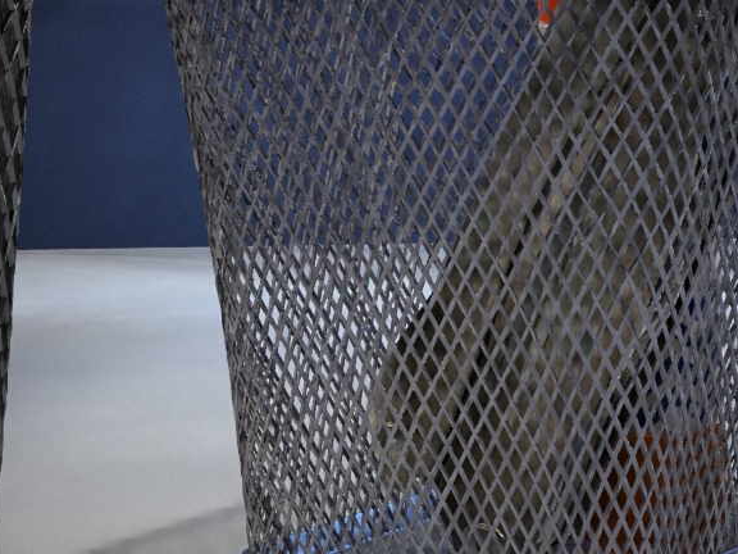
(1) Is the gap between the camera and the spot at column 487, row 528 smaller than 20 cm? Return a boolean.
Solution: false
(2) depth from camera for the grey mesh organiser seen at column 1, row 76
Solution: From where the picture was taken, the grey mesh organiser seen at column 1, row 76 is about 34.7 cm away.
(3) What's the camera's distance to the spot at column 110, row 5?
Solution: Seen from the camera, the spot at column 110, row 5 lies at a depth of 103.3 cm.
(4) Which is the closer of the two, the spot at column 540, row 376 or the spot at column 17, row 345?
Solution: Between the spot at column 540, row 376 and the spot at column 17, row 345, the one more in the foreground is the spot at column 540, row 376.
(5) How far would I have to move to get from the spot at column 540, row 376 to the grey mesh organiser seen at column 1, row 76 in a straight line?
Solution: The grey mesh organiser seen at column 1, row 76 lies at a distance from the spot at column 540, row 376 of about 20.6 cm.
